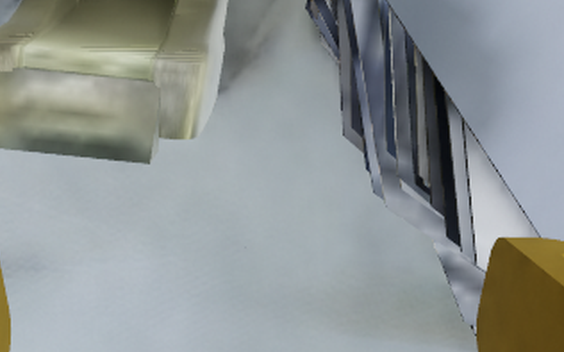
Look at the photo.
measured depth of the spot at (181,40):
22 cm.
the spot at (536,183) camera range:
20 cm.
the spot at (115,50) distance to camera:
21 cm.
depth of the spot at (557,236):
21 cm.
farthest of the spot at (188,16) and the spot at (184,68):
The spot at (188,16).
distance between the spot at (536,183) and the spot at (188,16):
10 cm.
